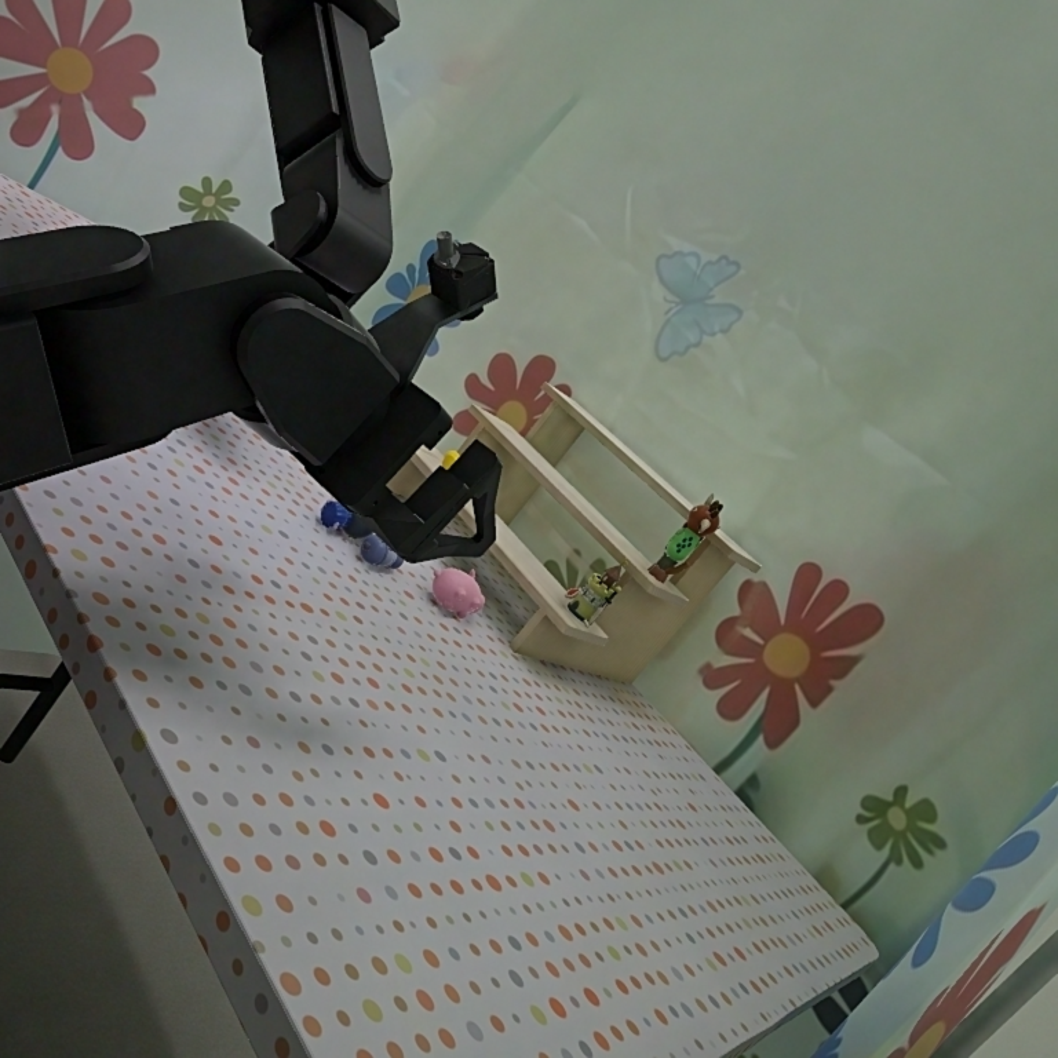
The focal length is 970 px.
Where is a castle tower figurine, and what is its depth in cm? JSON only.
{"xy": [597, 595], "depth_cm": 80.1}
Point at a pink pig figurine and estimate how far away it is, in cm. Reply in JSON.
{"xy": [470, 599], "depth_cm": 76.9}
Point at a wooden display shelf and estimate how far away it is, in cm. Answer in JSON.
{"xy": [571, 644], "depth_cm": 83.8}
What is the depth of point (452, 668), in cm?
68.0
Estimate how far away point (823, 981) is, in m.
0.655
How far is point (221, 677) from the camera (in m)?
0.476
